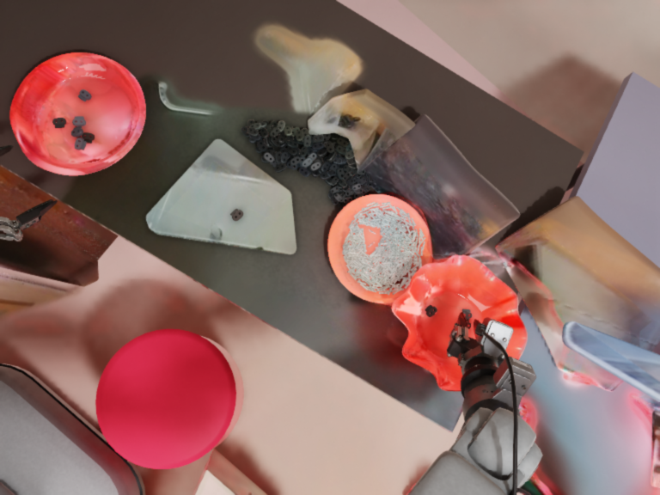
What is the depth separation between the translucent plastic plate at (262, 223) and the point at (600, 75), the farther of the two (inches)? Digits only. 22.2
What is the depth value of the red bowl at (110, 97) (inches)? Digits only. 41.3
how far is it the orange dish at (345, 216) to the translucent plastic plate at (262, 223)
Report lengths in inches. Digits only. 5.9
Which lies at a shorter distance from the camera: the point at (65, 132) or the point at (63, 221)? point at (65, 132)
Is it the case that the point at (503, 67) is closer to the camera than the point at (304, 154)? no
